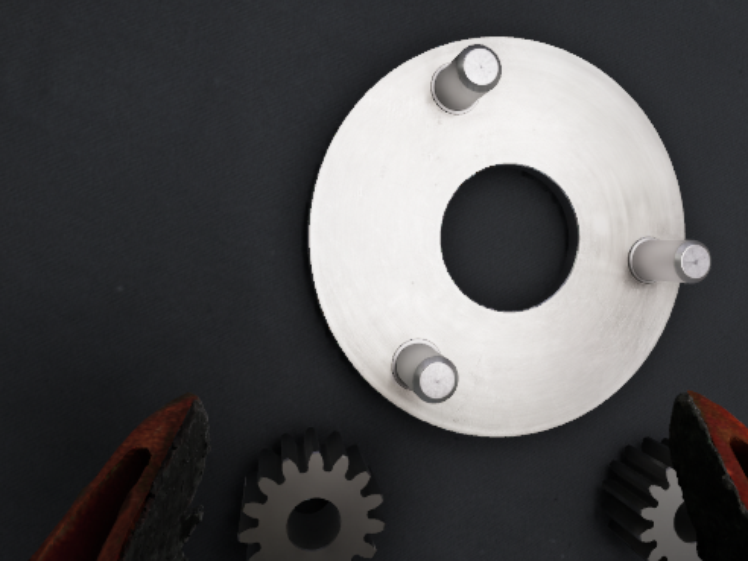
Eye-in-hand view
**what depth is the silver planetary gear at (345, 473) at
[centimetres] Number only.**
18.4

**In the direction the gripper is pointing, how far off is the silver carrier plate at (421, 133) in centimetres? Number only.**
12.1

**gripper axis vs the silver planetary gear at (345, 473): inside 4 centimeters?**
nope

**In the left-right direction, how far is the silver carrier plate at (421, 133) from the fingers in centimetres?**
0.3 left

